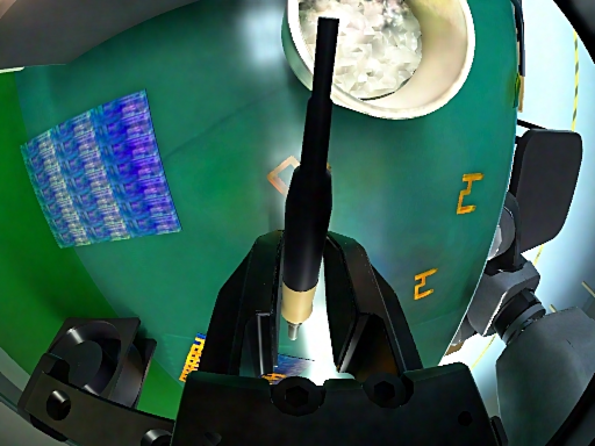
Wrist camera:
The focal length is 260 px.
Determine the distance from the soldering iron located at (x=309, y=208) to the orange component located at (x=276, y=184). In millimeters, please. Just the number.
87

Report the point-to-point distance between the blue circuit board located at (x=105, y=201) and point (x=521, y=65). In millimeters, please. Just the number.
331

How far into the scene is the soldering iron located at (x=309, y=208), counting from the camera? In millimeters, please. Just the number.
75

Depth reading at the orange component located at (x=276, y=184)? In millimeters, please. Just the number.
158

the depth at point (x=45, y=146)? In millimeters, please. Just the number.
120

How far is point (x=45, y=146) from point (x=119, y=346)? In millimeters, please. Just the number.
208

